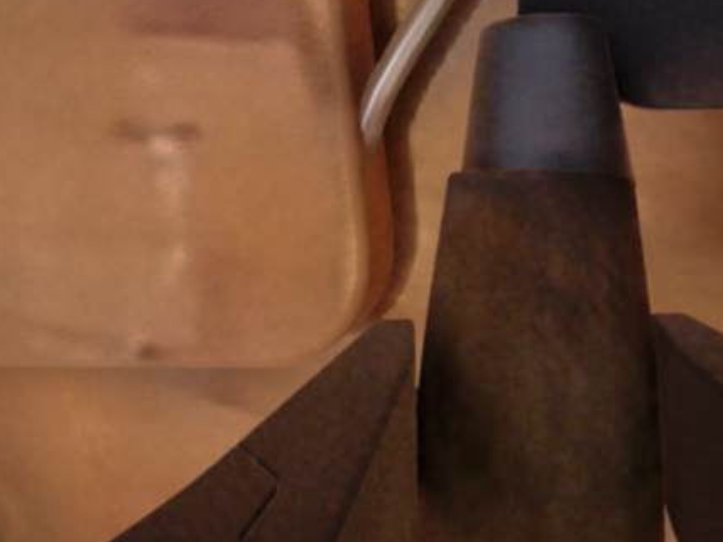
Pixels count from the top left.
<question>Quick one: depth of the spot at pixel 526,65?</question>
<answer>10.3 cm</answer>
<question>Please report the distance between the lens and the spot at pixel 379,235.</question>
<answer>19.1 cm</answer>
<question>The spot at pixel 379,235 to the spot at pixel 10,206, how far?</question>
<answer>7.9 cm</answer>
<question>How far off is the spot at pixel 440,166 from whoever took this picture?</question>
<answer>19.2 cm</answer>
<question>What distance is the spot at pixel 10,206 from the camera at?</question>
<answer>21.3 cm</answer>
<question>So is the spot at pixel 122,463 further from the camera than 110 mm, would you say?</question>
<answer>yes</answer>
